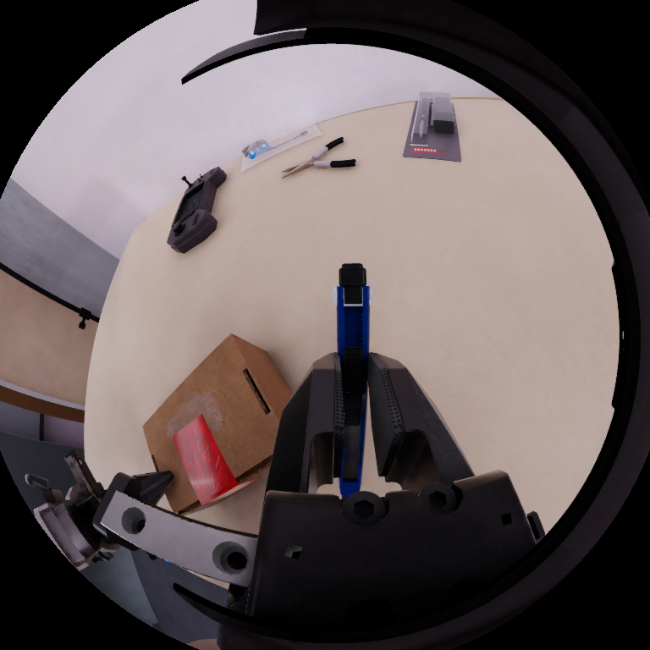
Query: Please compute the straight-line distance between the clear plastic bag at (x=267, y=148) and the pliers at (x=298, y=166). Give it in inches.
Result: Roughly 5.4 in.
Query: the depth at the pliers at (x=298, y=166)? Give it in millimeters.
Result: The camera is 327 mm from the pliers at (x=298, y=166).
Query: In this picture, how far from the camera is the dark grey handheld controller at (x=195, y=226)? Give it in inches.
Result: It's about 12.5 in away.
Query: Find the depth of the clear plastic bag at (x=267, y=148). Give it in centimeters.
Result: 38.2 cm.
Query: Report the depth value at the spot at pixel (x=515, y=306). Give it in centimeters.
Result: Close to 16.3 cm.
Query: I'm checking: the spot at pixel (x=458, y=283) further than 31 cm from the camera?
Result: no
